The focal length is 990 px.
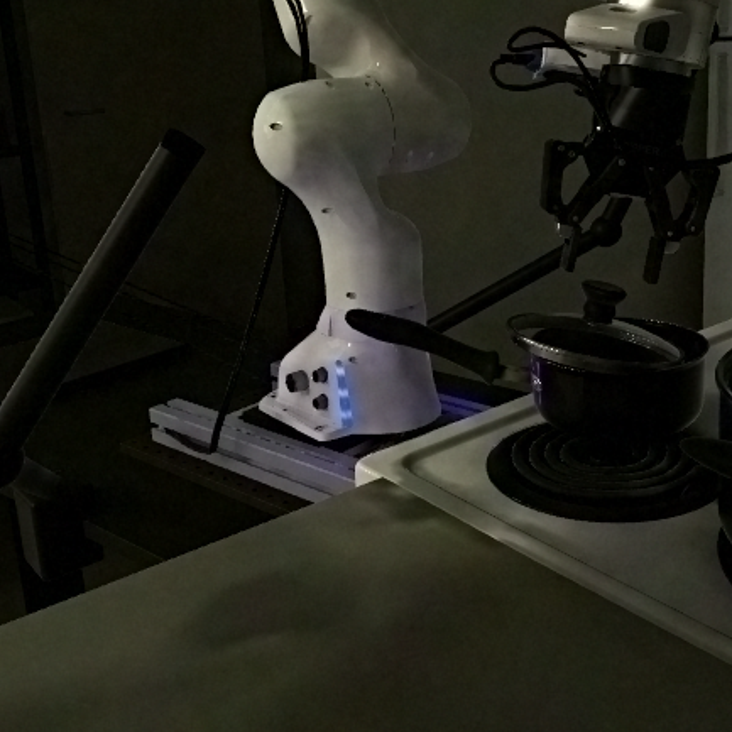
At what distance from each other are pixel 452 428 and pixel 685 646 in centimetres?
34.1

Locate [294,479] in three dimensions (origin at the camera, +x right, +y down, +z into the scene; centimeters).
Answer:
(-7.8, 12.5, 112.8)

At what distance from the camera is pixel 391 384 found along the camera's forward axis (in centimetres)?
110.2

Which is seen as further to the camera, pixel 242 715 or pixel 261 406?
pixel 261 406

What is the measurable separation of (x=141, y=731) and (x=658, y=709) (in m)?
0.26

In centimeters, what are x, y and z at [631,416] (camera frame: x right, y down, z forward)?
(20.8, 3.9, 77.5)

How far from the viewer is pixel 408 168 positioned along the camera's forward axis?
1.07m

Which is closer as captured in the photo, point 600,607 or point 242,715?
point 242,715

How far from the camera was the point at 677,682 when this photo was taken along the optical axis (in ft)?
1.75

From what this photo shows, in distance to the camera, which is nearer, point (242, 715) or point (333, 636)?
point (242, 715)

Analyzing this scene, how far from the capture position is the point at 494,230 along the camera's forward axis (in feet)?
7.86

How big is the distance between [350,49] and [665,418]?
21.12 inches

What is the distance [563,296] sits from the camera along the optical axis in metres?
2.60

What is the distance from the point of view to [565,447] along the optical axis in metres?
0.80

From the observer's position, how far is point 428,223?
7.449ft

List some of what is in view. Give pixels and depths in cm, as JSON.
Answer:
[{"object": "small black saucepan", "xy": [582, 404], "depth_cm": 78.6}, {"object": "glass lid", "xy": [626, 354], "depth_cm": 76.4}]

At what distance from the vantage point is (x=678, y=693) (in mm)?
525

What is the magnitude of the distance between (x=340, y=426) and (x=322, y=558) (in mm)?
438
